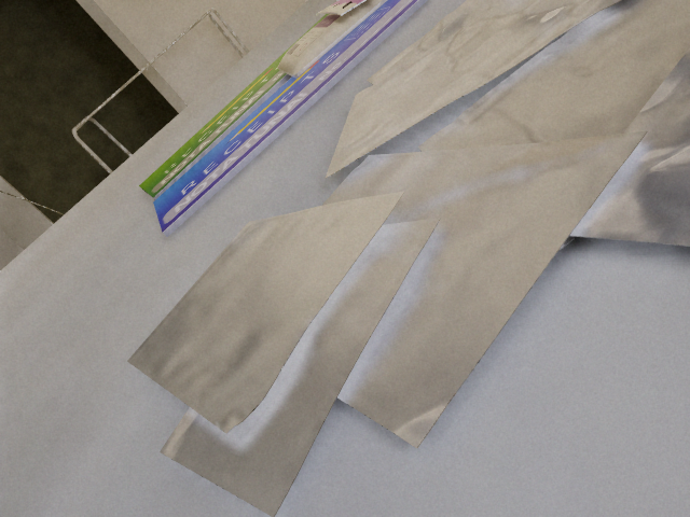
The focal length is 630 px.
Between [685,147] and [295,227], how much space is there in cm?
12.8

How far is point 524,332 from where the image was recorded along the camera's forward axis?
11.7 cm

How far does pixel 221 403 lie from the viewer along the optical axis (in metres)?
0.158

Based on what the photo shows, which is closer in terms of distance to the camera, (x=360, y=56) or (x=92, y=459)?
(x=92, y=459)

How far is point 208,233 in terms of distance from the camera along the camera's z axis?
0.302 metres

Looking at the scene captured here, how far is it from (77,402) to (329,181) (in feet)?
0.430

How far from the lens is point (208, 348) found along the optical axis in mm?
191

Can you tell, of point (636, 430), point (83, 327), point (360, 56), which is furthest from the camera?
point (360, 56)

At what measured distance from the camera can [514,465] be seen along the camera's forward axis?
97mm

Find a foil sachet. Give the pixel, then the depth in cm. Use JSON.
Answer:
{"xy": [521, 39], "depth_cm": 21.3}

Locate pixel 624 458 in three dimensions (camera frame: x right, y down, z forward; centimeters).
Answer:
(3.9, 2.8, 8.7)

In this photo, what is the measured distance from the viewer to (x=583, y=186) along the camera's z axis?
128 mm

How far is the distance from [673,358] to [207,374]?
12.2cm

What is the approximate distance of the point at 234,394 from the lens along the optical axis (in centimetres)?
15.7

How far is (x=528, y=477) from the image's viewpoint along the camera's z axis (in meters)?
0.094

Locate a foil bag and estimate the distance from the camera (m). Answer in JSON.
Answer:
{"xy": [257, 281], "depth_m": 0.205}

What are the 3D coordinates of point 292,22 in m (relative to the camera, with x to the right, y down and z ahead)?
(-0.059, -0.269, 0.715)

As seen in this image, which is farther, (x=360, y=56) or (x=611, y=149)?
(x=360, y=56)

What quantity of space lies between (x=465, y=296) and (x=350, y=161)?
107mm
